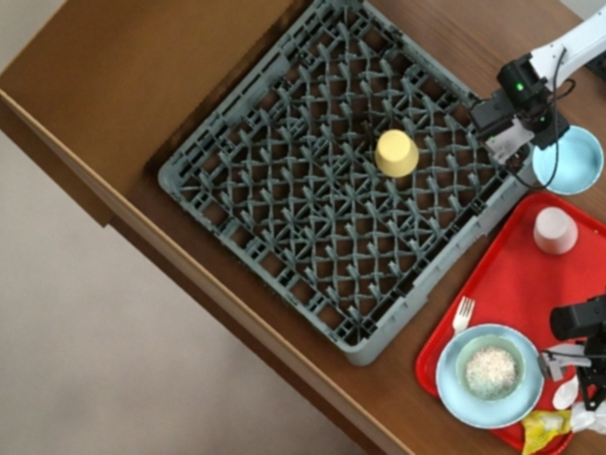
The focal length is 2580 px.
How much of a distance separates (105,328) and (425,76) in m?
1.136

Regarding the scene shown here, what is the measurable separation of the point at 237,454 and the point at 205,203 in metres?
0.854

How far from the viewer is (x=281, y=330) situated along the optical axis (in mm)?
4578

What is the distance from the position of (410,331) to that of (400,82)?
45.5 cm

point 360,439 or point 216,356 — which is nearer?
point 360,439

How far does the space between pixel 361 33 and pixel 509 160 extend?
493mm

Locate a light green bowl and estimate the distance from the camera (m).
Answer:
[504, 343], 4.464 m

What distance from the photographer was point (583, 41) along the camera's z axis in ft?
13.531

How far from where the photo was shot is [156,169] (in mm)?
4688

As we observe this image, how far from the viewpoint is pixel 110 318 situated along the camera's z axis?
17.843ft

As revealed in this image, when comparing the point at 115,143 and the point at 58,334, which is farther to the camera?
the point at 58,334

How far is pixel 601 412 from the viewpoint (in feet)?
13.960

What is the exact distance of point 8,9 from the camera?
5.642m

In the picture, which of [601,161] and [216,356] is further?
[216,356]

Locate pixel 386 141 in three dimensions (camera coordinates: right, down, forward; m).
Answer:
(0.145, -0.148, 4.464)

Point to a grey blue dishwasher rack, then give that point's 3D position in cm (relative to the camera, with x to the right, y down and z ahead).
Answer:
(172, 167), at (-23.1, -10.7, 459.5)

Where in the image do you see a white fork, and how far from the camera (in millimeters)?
[459,319], 4519 millimeters

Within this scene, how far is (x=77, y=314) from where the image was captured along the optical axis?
5.453 metres

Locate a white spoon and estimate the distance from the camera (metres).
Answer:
(565,390), 4.459 metres

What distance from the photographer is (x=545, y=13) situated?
4.632 meters

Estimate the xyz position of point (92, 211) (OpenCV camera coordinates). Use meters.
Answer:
(-0.374, -0.028, 4.588)
